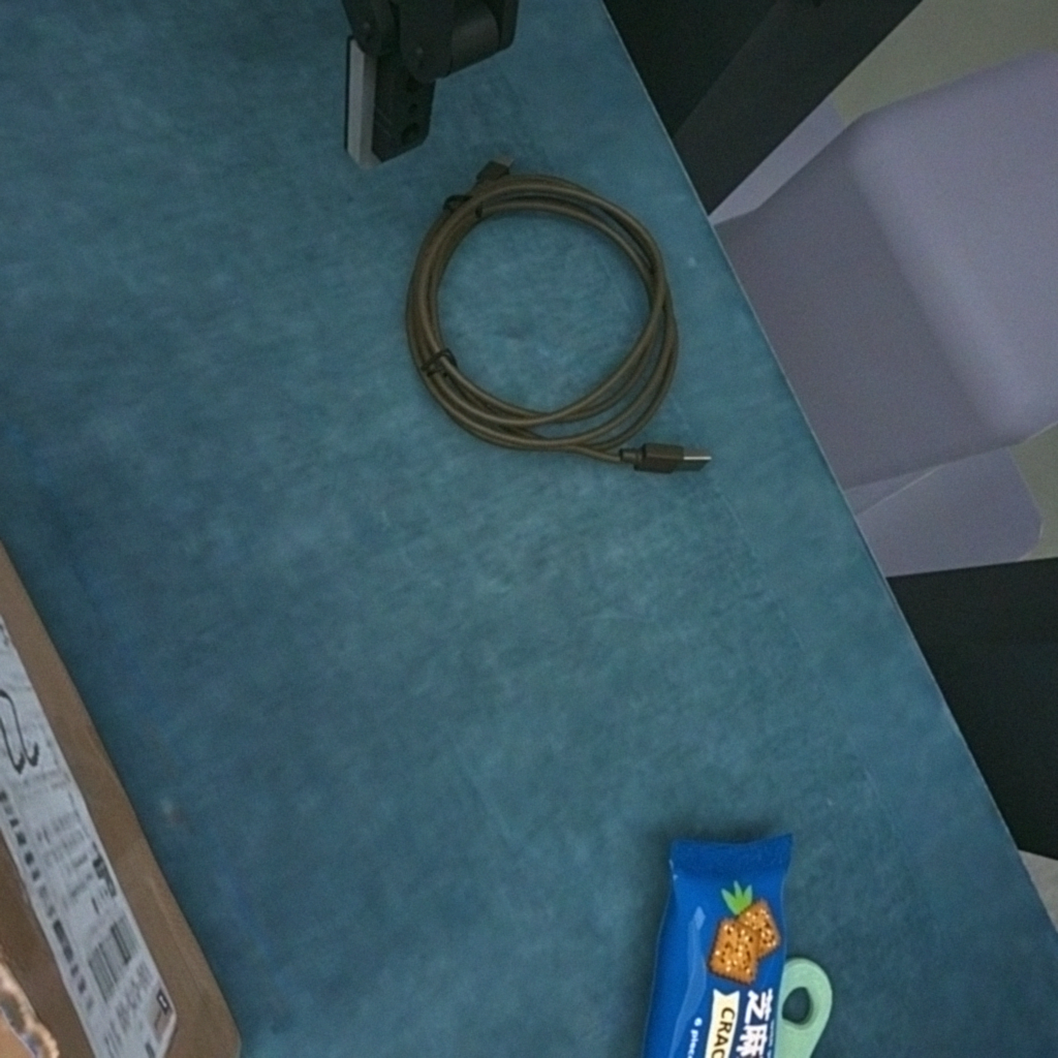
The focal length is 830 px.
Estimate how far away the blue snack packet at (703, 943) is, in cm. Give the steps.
Real size ≈ 4.9 cm
Edges: (657, 938), (786, 953)
Size in pixels = √((786 − 657)² + (953 − 938)²) = 130 px
Distance from the camera = focal length × real size / size in pixels = 830 × 4.9 / 130 = 31.3 cm
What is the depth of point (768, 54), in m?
0.477
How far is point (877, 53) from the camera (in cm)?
143.0
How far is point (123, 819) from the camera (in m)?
0.260
